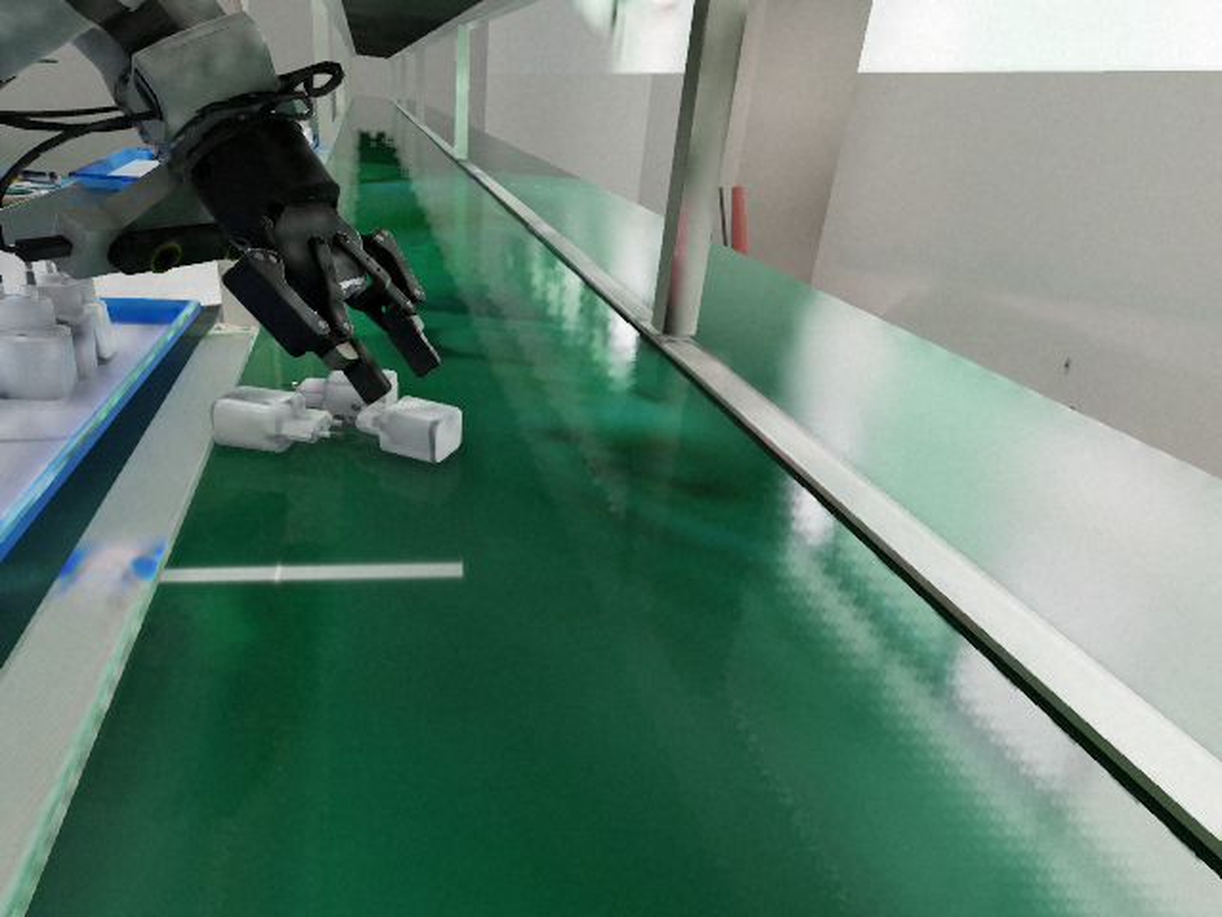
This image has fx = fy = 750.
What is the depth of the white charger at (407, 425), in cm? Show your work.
Physical size ≈ 6.8 cm
Endpoints: (359, 413), (460, 439)
Apparent size = √((460 − 359)² + (439 − 413)²) = 104 px
Distance from the camera = focal length × physical size / apparent size = 750 × 6.8 / 104 = 49.0 cm
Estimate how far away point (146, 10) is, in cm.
40.6
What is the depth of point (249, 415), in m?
0.472
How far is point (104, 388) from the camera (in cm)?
51.2
